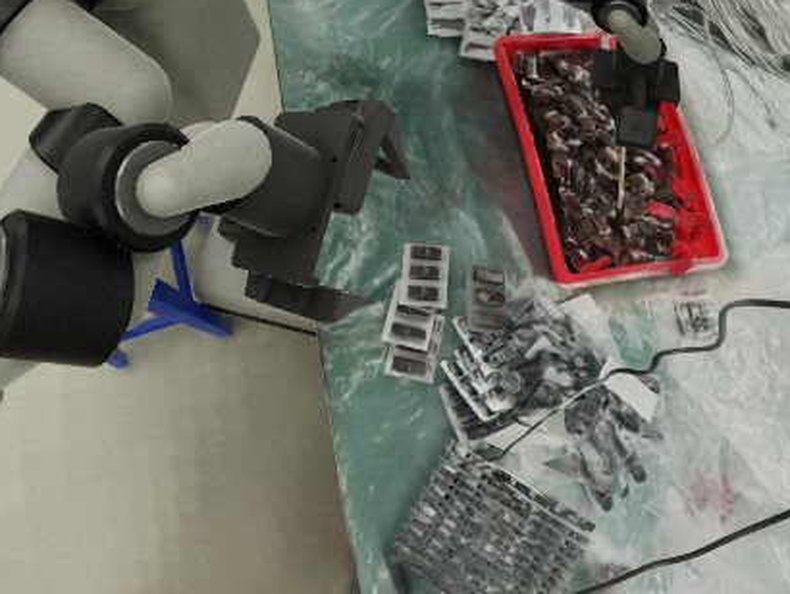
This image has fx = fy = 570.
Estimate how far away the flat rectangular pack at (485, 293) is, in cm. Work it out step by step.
Actual size ≈ 8.5 cm
Opposite edges: (485, 266), (487, 333)
Size in the image = sqrt((487 - 485)^2 + (333 - 266)^2) = 67 px
Distance from the camera = focal length * actual size / size in the image = 570 * 8.5 / 67 = 72.3 cm
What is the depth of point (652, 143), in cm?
47.9
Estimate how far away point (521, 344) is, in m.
0.684
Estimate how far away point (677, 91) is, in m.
0.490
